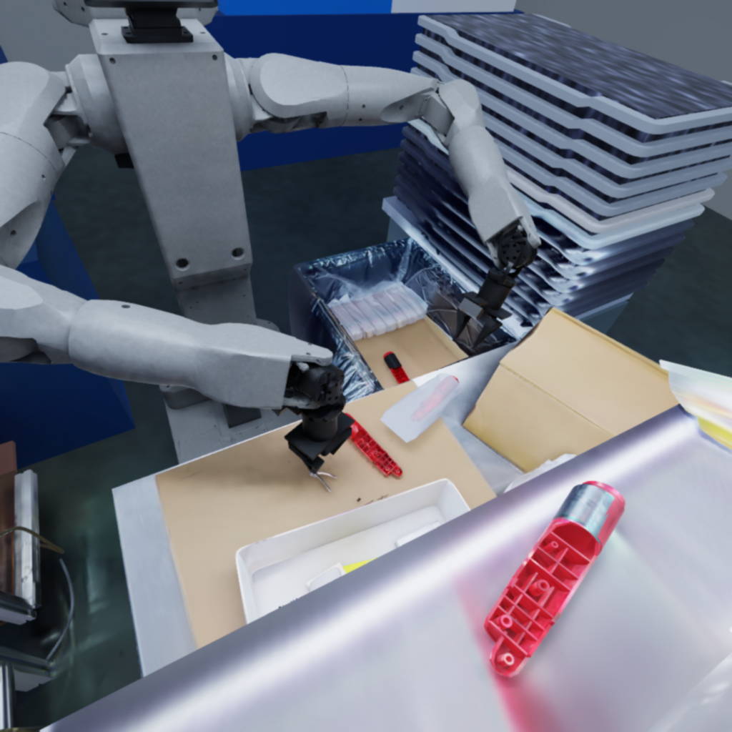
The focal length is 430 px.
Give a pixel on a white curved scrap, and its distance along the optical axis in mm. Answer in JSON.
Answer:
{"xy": [713, 392], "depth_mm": 471}

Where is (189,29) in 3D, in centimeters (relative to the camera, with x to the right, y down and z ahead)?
(-29.5, -56.4, 71.3)

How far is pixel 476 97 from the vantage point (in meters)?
0.969

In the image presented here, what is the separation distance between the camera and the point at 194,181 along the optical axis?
0.809 m

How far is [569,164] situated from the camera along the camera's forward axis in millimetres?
967

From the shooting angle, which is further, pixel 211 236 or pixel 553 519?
pixel 211 236

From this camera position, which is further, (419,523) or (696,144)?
(696,144)

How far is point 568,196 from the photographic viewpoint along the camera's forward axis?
102.8cm

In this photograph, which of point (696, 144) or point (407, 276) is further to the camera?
point (407, 276)

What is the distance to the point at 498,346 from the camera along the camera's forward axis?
3.835ft

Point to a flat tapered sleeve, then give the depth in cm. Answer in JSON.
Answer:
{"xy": [422, 409], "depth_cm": 87.9}

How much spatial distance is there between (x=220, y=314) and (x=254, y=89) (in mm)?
535

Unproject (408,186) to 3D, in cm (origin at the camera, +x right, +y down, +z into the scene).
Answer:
(15.5, -65.5, 154.9)

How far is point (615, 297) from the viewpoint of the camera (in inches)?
51.17

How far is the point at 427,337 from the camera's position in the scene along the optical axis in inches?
57.64

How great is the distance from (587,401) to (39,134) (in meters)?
1.039

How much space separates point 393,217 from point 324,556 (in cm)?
129.6

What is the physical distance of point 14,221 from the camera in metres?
0.612

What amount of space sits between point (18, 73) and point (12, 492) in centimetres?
127.8
